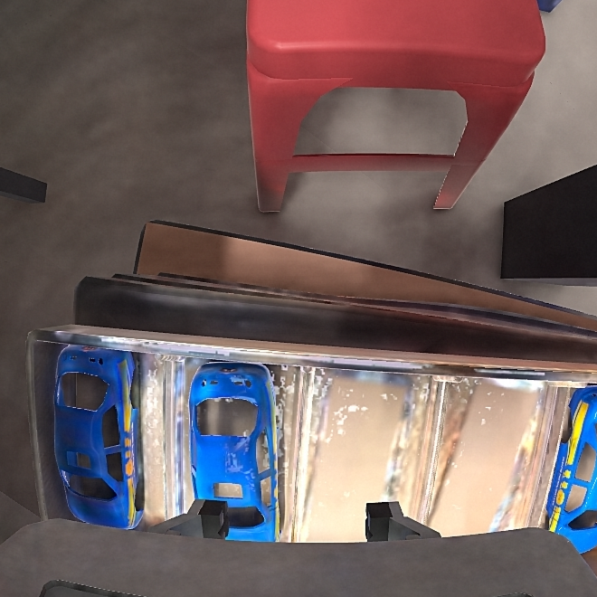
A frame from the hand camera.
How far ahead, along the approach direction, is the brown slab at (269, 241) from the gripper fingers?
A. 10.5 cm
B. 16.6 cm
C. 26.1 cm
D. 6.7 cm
C
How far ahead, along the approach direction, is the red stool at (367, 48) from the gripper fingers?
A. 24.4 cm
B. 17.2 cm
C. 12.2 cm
C
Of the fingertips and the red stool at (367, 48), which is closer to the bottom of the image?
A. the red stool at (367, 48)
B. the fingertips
B
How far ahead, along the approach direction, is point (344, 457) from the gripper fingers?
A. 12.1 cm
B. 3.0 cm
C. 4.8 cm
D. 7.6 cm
D
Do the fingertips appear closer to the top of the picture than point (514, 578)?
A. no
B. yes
B
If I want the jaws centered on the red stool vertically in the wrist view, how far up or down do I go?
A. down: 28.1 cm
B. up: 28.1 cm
B
